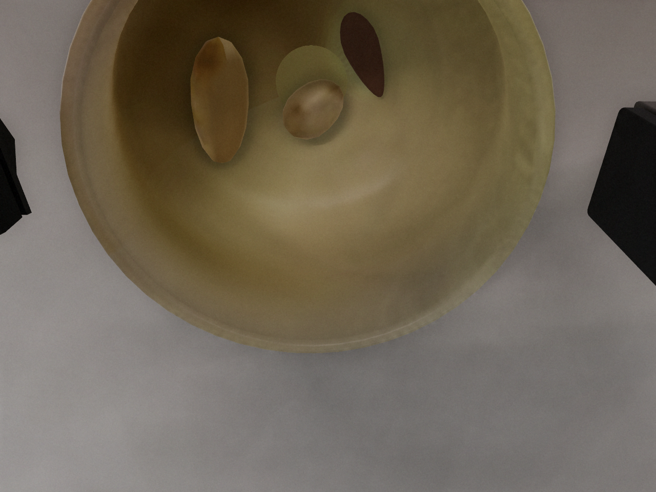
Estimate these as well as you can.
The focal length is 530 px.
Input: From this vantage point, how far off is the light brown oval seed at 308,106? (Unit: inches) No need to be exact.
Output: 4
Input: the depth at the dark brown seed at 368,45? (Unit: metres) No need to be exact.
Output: 0.11
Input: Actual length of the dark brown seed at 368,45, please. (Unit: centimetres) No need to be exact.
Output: 2
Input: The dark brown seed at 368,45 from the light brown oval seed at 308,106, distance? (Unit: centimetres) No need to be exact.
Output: 2
